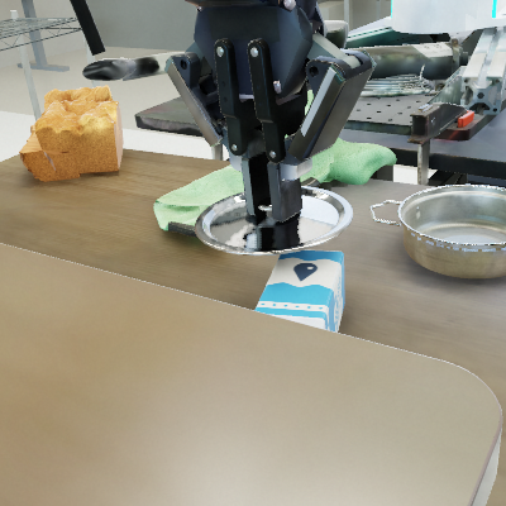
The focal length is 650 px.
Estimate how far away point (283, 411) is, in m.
0.15
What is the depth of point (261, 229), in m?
0.39
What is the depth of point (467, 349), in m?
0.36
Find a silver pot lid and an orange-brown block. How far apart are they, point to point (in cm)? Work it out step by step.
Silver pot lid: at (248, 233), depth ≈ 38.6 cm
Orange-brown block: at (63, 149), depth ≈ 66.6 cm
Gap in the image plane ≈ 21.1 cm
Depth gap = 66.6 - 38.6 = 28.0 cm
Total distance = √(gap in the image plane² + depth gap²) = √(21.1² + 28.0²) = 35.1 cm
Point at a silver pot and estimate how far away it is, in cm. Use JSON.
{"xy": [463, 223], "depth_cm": 49.7}
